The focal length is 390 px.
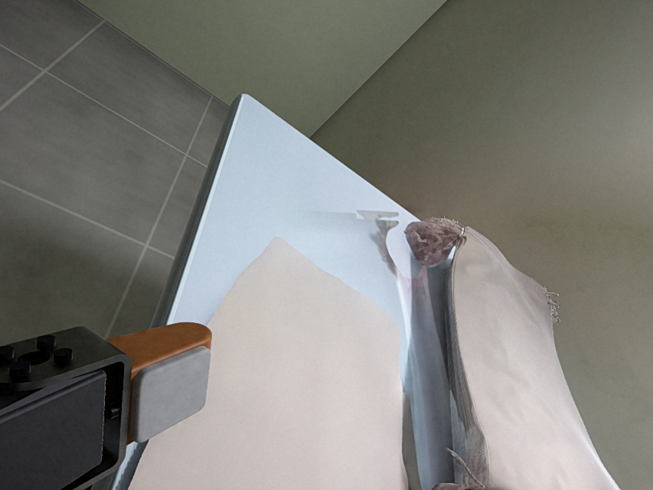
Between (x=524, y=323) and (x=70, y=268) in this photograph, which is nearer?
(x=524, y=323)

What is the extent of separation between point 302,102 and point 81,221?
1073mm

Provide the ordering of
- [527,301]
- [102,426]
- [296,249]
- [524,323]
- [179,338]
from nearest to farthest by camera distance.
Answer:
[102,426], [179,338], [296,249], [524,323], [527,301]

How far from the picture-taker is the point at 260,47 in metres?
1.62

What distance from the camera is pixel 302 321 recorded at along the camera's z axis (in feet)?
0.93

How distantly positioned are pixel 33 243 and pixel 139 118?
2.035ft

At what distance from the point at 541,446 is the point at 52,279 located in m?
1.02

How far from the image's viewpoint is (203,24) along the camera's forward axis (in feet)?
5.15

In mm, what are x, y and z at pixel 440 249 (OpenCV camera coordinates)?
(131, 6, 443)

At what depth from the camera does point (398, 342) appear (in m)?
0.35

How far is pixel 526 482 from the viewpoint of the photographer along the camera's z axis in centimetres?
25.0

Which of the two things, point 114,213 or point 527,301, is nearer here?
point 527,301

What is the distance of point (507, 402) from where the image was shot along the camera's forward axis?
11.95 inches

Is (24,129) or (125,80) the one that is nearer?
(24,129)

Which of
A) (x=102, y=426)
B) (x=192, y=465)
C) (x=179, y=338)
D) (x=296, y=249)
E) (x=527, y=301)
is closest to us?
(x=102, y=426)

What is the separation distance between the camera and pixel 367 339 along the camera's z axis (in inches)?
12.71

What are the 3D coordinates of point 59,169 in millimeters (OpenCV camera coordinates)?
(-708, -200, 1096)

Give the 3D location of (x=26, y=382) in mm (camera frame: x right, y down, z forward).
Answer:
(-64, 29, 88)

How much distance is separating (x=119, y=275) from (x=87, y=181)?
29.9cm

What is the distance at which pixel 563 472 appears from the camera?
27.0 centimetres

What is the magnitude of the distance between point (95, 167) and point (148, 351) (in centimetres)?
124.5

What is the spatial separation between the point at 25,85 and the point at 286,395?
1359mm

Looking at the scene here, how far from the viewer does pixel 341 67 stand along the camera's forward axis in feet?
5.49
